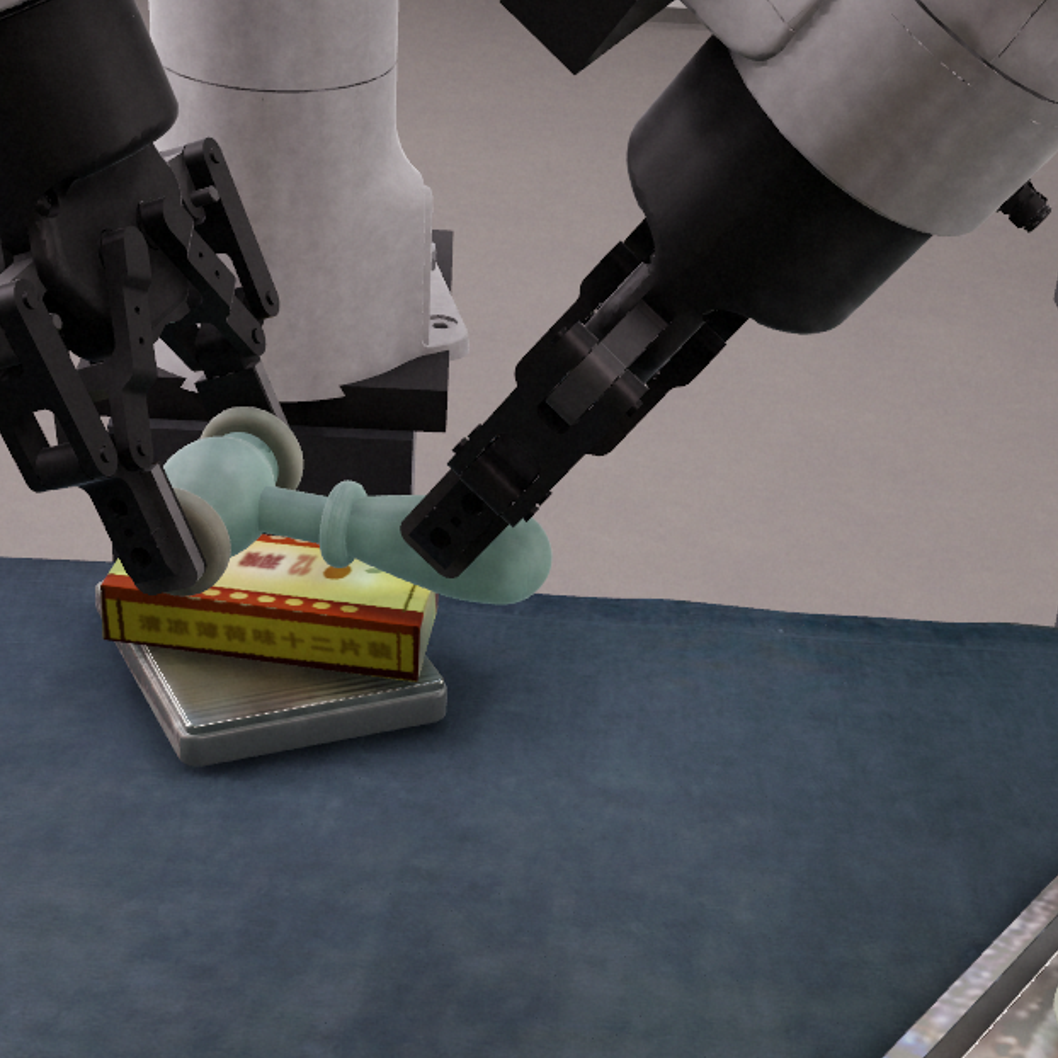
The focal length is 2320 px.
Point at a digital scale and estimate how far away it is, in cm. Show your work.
Location: (274, 699)
Edge pixels: (148, 703), (443, 716)
Size in pixels = √((443 - 148)² + (716 - 703)²) = 295 px
Real size ≈ 10.9 cm
Distance from the camera = focal length × real size / size in pixels = 2320 × 10.9 / 295 = 85.7 cm
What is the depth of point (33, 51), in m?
0.624
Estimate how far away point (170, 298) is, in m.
0.691
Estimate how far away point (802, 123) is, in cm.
54.1
